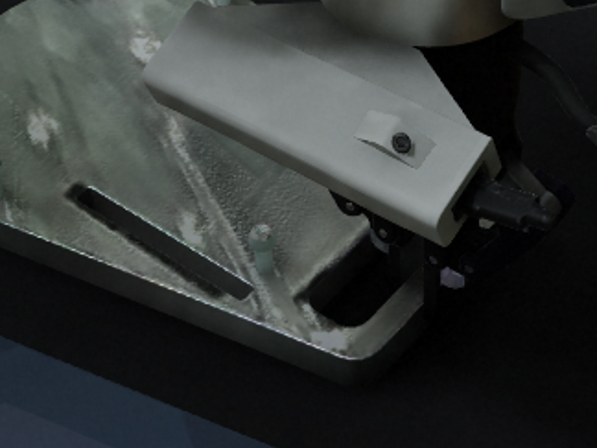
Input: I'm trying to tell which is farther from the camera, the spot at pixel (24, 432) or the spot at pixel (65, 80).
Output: spot at pixel (65, 80)
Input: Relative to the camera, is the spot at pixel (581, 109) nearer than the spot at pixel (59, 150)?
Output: yes
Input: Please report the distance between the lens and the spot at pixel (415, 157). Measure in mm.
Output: 666
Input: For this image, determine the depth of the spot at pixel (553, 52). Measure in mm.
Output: 976
